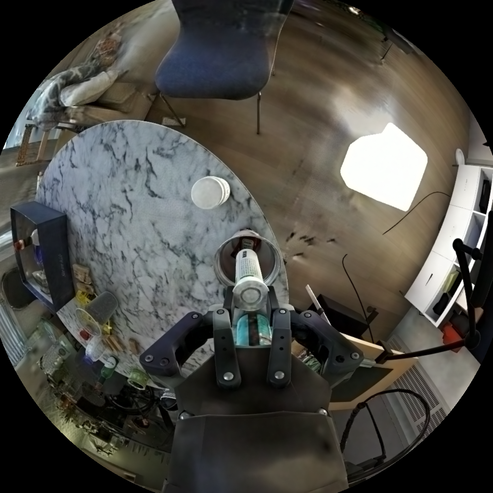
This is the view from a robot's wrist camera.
Q: How far must the end effector travel sideways and vertically to aim directly at the cup at 102,311?
A: Left: 384 millimetres; down: 177 millimetres
Q: In the image, to point at the small white tube at 247,256, up or down for the end effector?
A: Up
Q: how far in front of the tool tip is the cup at 102,311, along the approach
A: 127 millimetres
Q: Robot, how far forward along the gripper's pointing direction is the small white tube at 247,256 from your fingertips?
A: 47 millimetres
